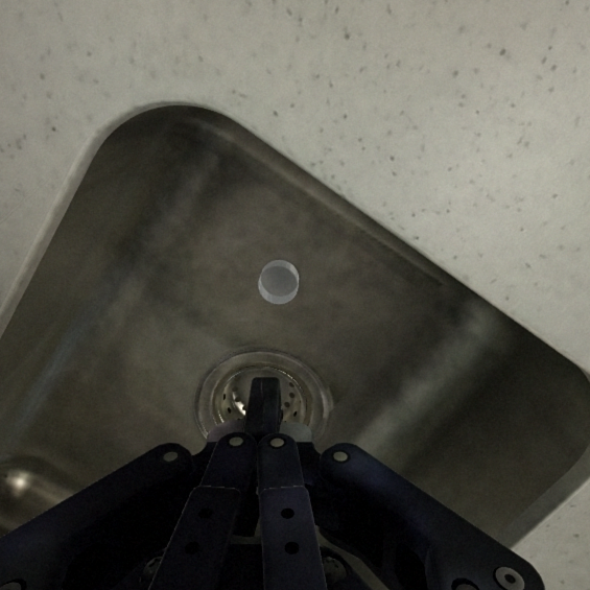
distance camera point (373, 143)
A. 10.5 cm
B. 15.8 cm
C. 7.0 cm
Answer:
B
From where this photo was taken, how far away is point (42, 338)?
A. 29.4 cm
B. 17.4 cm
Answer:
A
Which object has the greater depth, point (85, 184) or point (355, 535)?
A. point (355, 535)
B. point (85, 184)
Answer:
B
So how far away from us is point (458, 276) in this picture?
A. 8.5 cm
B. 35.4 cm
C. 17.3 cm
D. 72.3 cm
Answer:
C
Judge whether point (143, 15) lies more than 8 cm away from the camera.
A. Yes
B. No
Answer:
A
